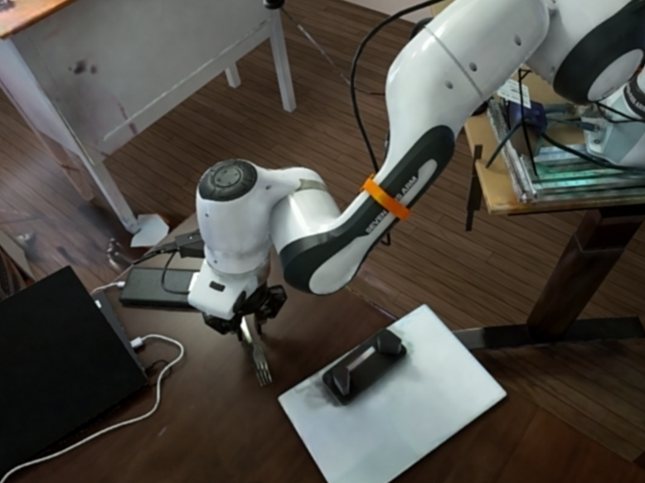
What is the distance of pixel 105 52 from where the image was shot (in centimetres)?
158.1

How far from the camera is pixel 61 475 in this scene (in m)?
0.745

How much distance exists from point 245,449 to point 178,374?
0.179 meters

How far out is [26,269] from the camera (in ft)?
6.449

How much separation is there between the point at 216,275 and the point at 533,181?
63.0 centimetres

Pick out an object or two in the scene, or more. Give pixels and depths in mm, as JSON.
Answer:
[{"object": "laptop", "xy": [52, 372], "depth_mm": 760}, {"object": "white board", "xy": [395, 398], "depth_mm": 755}, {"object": "metal utensil", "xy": [254, 354], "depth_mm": 828}]

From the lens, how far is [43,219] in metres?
2.167

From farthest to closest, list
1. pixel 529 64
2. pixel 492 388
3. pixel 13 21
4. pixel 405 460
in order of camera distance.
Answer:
pixel 13 21 → pixel 492 388 → pixel 405 460 → pixel 529 64

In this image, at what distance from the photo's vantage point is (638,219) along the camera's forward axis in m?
1.031

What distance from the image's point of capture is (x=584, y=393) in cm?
147.0

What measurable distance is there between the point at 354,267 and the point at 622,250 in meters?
0.840

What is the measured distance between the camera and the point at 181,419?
778mm

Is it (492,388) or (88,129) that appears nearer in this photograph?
(492,388)

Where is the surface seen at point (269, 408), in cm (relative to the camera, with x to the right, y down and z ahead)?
(-8.5, 26.7, 77.4)

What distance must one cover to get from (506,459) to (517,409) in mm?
78

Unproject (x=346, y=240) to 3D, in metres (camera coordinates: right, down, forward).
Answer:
(0.028, 0.000, 0.560)

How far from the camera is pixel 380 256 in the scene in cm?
186.3

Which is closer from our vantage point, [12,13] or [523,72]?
[523,72]
